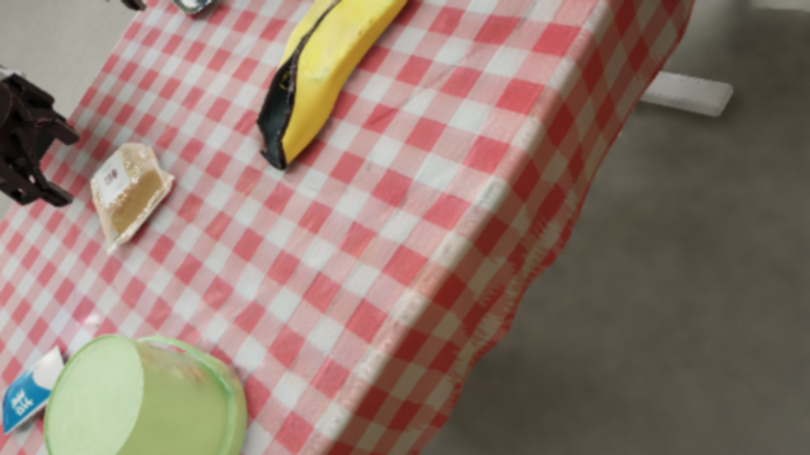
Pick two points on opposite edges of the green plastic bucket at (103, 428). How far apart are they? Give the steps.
Real size ≈ 16.1 cm
Opposite edges: (51, 389), (224, 434)
Size in pixels = √((224 − 51)² + (434 − 389)²) = 179 px
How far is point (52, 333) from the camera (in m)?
0.834
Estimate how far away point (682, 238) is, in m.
1.173
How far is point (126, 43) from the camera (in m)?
1.014
